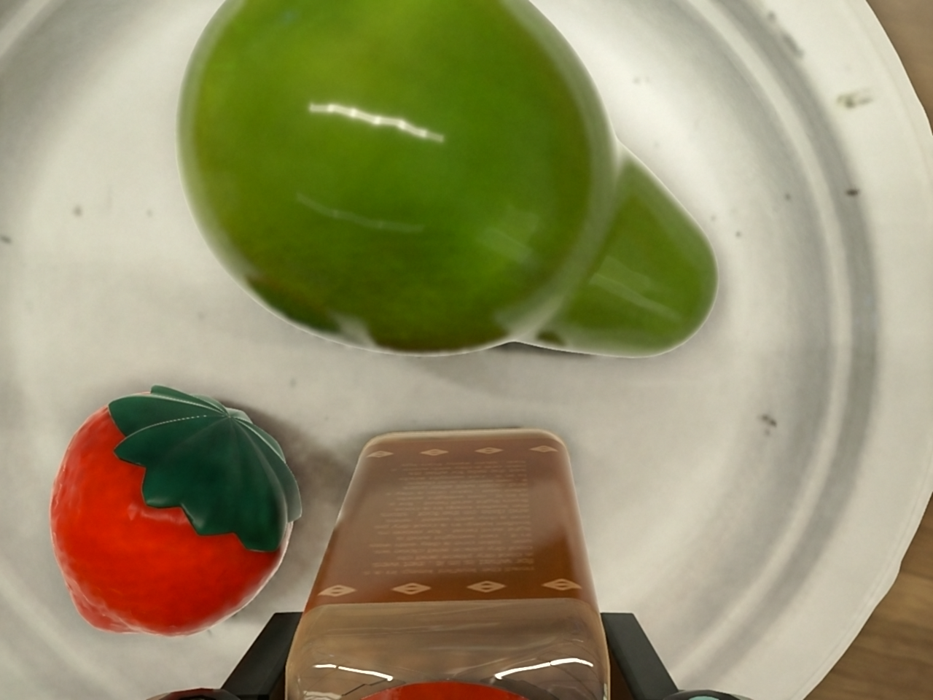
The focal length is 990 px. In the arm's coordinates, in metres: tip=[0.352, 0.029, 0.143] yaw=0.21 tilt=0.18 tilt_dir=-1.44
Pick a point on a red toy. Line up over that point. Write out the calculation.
Red toy: pixel (182, 555)
Spot straight below the gripper: (461, 540)
Error right in the image ≈ -0.047 m
Error up in the image ≈ 0.015 m
Image right, in the arm's axes = (cos(yaw), sin(yaw)) = (cos(0.21), sin(0.21)) = (0.978, 0.208)
Image up, in the arm's axes = (-sin(yaw), cos(yaw)) = (-0.208, 0.978)
Move = error right · image right + error up · image up = -0.047 · (0.978, 0.208) + 0.015 · (-0.208, 0.978) = (-0.049, 0.005) m
Goal = tip + move = (0.352, 0.029) + (-0.049, 0.005) = (0.303, 0.034) m
Length of the move = √((-0.049)² + 0.005²) = 0.049 m
Lined up before the move (within 0.02 m)? 0.049 ≥ 0.02, so no
